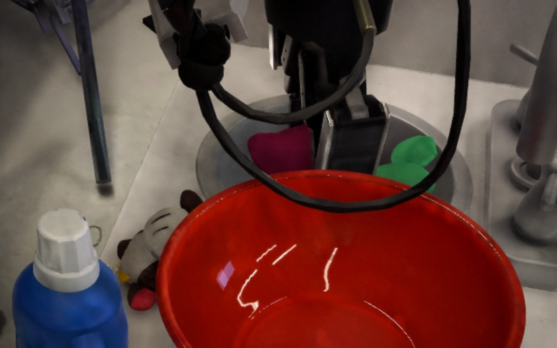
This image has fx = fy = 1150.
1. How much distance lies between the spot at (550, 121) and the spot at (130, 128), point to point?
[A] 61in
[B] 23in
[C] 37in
[C] 37in
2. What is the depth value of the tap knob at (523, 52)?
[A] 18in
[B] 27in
[B] 27in
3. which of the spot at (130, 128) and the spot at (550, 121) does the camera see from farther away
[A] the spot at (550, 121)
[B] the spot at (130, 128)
[B] the spot at (130, 128)
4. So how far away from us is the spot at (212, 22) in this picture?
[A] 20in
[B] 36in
[A] 20in
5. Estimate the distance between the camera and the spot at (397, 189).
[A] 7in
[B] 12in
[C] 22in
[C] 22in
